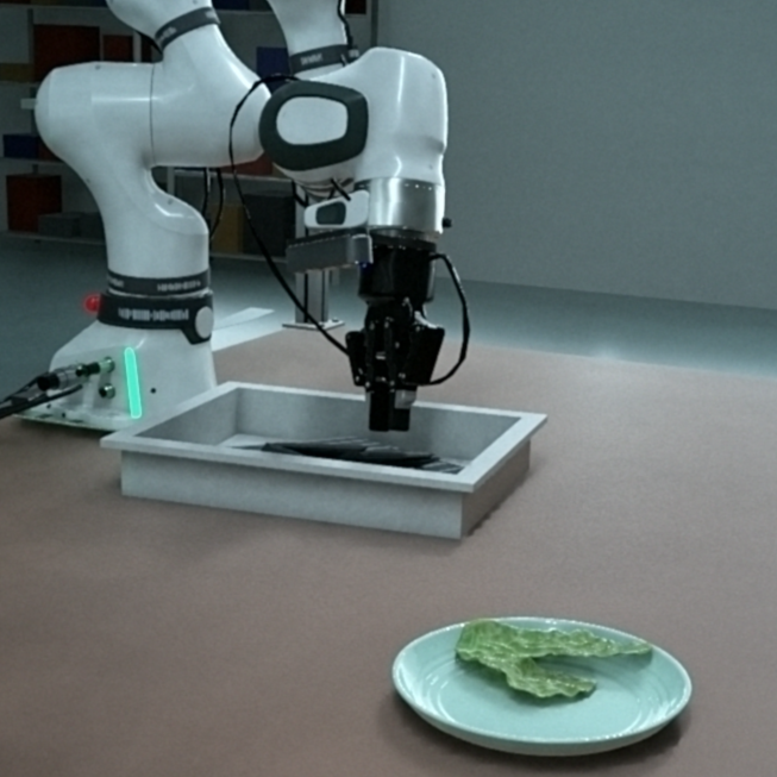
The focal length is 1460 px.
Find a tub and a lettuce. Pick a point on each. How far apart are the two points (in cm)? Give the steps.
Tub: at (155, 447), depth ≈ 138.4 cm
Lettuce: at (505, 650), depth ≈ 103.6 cm
Offset across the image ≈ 34.8 cm
Depth offset = 138.4 - 103.6 = 34.8 cm
Total distance = √(offset across the image² + depth offset²) = √(34.8² + 34.8²) = 49.2 cm
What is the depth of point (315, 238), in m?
1.36
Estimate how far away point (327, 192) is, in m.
1.48
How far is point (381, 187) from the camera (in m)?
1.38
